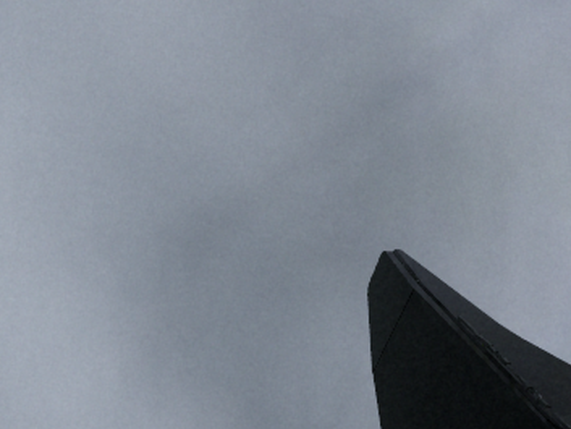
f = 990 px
The spot at (452, 81) closer than 50 cm to the lens? (yes/no)
yes

does the spot at (395, 38) sit closer to the lens than the spot at (376, 293) does
(yes/no)
no

How far back from the lens is the spot at (526, 318)?
around 37.0 cm

Distance of the spot at (211, 407) from the lens?
around 35.8 cm

Tell me the distance from the camera to the spot at (160, 250).
around 35.3 cm

Distance of the spot at (376, 293) relative to the spot at (160, 250)?
around 21.0 cm

